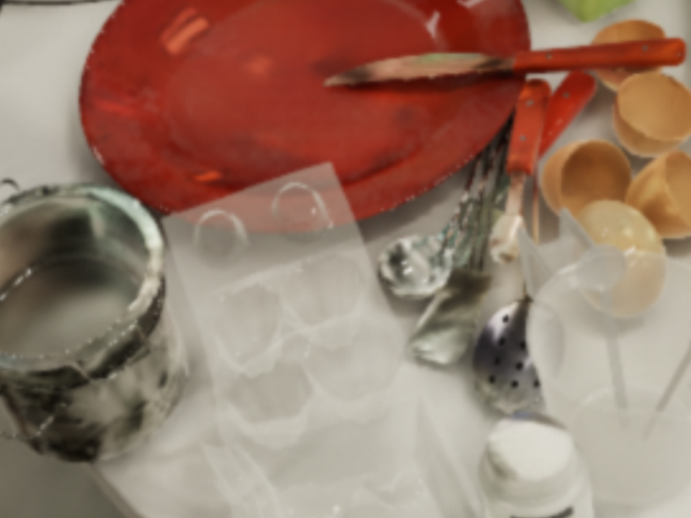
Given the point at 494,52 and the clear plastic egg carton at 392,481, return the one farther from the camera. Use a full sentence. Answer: Between the point at 494,52 and the clear plastic egg carton at 392,481, the greater distance from the camera belongs to the point at 494,52.
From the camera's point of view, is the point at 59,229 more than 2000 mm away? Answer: No
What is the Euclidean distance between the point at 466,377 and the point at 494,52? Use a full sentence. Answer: The vector from the point at 466,377 to the point at 494,52 has a length of 207 mm.
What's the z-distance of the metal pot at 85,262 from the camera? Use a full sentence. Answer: The metal pot at 85,262 appears at a camera distance of 790 mm.
